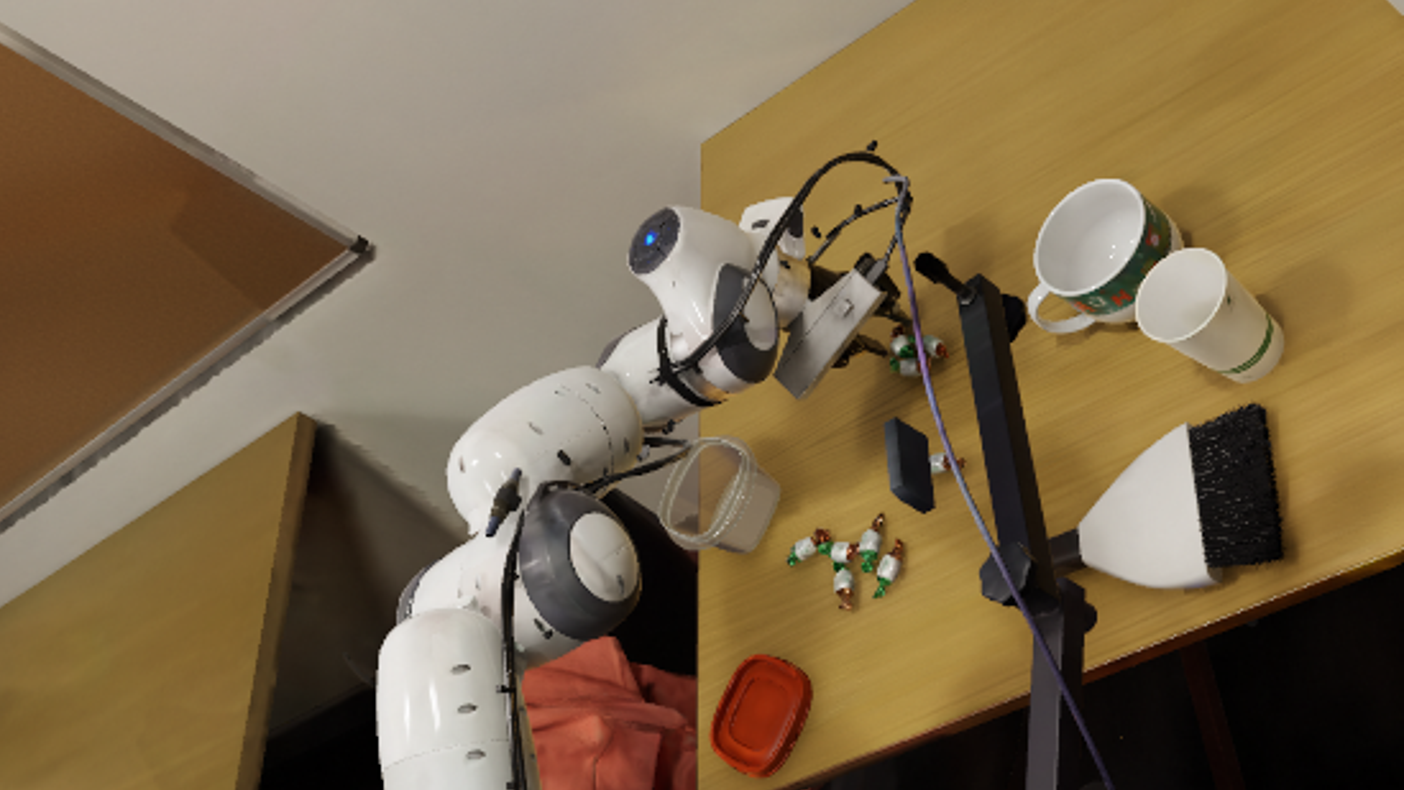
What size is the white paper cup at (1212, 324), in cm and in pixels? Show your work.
Physical span ≈ 12.9 cm
Edge pixels: (1153, 266), (1263, 375)
Apparent span = √((1263 − 1153)² + (375 − 266)²) = 155 px
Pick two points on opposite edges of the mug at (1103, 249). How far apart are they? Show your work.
Physical span ≈ 16.2 cm
Edge pixels: (1046, 331), (1142, 194)
Apparent span = √((1142 − 1046)² + (331 − 194)²) = 167 px
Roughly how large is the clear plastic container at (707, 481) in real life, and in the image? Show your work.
Physical span ≈ 12.0 cm
Edge pixels: (695, 549), (747, 445)
Apparent span = √((747 − 695)² + (549 − 445)²) = 116 px
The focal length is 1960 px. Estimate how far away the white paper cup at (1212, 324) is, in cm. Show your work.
Depth = focal length × physical span ÷ apparent span = 1960 × 12.9 ÷ 155 = 163.1 cm
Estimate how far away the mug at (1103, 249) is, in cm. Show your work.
Depth = focal length × physical span ÷ apparent span = 1960 × 16.2 ÷ 167 = 190.1 cm
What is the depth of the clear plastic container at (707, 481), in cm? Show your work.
Depth = focal length × physical span ÷ apparent span = 1960 × 12.0 ÷ 116 = 202.8 cm
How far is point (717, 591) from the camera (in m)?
2.06
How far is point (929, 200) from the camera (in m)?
2.11
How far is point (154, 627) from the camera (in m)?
3.01
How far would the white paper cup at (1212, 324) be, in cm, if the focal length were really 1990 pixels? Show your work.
Depth = focal length × physical span ÷ apparent span = 1990 × 12.9 ÷ 155 = 165.6 cm
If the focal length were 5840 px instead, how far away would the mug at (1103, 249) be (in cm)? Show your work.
Depth = focal length × physical span ÷ apparent span = 5840 × 16.2 ÷ 167 = 566.5 cm
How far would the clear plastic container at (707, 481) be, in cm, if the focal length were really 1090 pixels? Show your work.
Depth = focal length × physical span ÷ apparent span = 1090 × 12.0 ÷ 116 = 112.8 cm
